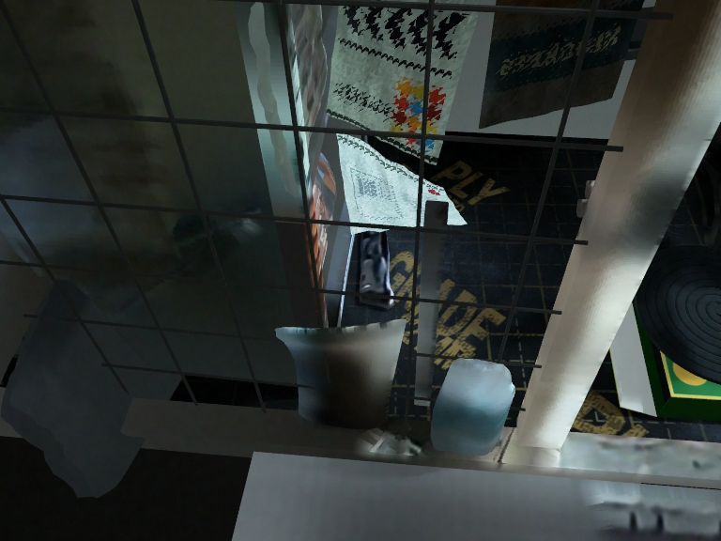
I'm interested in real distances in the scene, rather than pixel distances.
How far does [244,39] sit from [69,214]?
0.574ft

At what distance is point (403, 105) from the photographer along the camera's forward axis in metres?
0.28

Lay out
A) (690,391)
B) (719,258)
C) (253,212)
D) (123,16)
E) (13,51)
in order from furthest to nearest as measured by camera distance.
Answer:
(719,258)
(690,391)
(253,212)
(13,51)
(123,16)

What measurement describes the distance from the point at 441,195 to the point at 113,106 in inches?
6.38

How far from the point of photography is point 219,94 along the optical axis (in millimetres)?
294

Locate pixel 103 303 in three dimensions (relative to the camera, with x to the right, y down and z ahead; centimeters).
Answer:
(-17.7, 2.3, 44.3)

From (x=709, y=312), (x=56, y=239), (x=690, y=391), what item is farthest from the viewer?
(x=709, y=312)

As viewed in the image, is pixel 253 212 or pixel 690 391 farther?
pixel 690 391

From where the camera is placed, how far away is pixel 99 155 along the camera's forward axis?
1.092ft

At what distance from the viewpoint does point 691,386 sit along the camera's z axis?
458mm

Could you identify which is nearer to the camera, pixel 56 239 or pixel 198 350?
pixel 56 239

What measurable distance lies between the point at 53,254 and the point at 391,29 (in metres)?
0.26

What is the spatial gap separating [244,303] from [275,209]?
0.10m

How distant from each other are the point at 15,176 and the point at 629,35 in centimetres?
31.5

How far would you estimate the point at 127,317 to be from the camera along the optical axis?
45.4 centimetres

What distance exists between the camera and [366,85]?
0.941 ft

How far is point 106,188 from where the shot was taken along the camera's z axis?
1.154 ft

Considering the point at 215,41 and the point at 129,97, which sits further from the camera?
the point at 129,97

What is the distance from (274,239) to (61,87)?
13.1 centimetres

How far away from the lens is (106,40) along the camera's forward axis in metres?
0.28

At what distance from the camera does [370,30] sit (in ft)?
0.89

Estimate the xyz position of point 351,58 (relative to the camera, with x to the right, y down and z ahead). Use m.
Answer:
(-0.004, -0.093, 0.283)

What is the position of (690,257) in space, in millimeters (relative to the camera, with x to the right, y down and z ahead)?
(270, -10, 527)
